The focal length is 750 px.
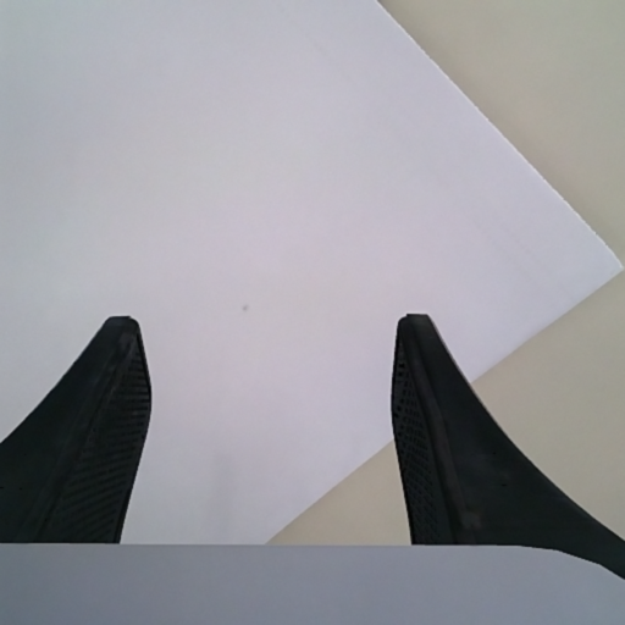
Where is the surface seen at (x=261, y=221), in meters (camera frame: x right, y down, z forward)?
(-0.018, -0.033, 0.273)

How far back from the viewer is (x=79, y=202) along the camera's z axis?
299 millimetres

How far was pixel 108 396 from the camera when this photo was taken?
129 millimetres

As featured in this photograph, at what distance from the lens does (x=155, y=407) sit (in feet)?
1.013

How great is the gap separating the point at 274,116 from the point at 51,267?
0.118m

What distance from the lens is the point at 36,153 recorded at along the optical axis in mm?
301

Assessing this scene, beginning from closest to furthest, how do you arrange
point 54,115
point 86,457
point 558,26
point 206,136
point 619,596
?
point 619,596
point 86,457
point 558,26
point 206,136
point 54,115

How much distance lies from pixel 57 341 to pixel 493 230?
18.7cm

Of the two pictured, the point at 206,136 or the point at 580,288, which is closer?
the point at 580,288

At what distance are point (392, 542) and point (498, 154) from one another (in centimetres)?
14.7

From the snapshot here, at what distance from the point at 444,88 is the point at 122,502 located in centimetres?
16.4

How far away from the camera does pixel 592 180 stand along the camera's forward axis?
0.231 m

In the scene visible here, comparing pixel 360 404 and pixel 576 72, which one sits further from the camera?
pixel 360 404

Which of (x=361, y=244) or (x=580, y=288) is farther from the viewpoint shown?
(x=361, y=244)

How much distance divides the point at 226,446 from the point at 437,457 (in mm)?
197

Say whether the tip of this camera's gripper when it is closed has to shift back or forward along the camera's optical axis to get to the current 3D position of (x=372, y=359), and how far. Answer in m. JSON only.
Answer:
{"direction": "forward", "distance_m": 0.114}

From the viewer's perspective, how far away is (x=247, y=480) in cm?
30.0

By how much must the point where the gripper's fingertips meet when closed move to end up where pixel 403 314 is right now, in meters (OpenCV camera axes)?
(0.040, -0.007, 0.106)

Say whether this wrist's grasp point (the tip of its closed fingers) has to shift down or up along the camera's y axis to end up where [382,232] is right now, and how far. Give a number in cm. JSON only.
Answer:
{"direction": "up", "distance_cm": 3.5}

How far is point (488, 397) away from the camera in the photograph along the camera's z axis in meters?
0.258

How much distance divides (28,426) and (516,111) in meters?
0.178

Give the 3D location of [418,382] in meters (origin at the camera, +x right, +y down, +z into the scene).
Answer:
(0.018, 0.012, 0.129)

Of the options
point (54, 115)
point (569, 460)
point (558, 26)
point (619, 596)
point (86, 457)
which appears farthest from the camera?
point (54, 115)

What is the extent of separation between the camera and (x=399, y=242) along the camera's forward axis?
256 mm

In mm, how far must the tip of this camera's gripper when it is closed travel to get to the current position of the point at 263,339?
129

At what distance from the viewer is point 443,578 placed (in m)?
0.026

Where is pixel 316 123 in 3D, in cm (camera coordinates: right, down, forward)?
(0.1, -6.4, 25.7)
